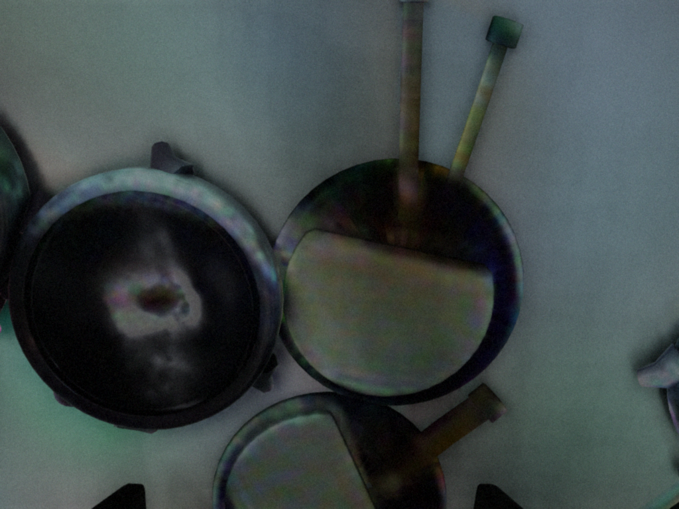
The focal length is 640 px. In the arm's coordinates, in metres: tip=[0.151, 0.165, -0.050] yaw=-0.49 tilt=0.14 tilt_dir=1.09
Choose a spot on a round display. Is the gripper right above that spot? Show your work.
Round display: pixel (440, 263)
Going straight down, the gripper lands at: (311, 483)
Error right in the image ≈ 0.020 m
Error up in the image ≈ 0.043 m
Image right, in the arm's axes = (cos(yaw), sin(yaw)) = (cos(-0.49), sin(-0.49)) = (0.882, -0.471)
Image up, in the arm's axes = (-sin(yaw), cos(yaw)) = (0.471, 0.882)
Move = error right × image right + error up × image up = 0.020 × (0.882, -0.471) + 0.043 × (0.471, 0.882) = (0.038, 0.029) m
Target = tip + move = (0.151, 0.165) + (0.038, 0.029) = (0.189, 0.194) m
Distance to move = √(0.038² + 0.029²) = 0.048 m
Lined up (within 0.02 m)? 0.048 ≥ 0.02, so no
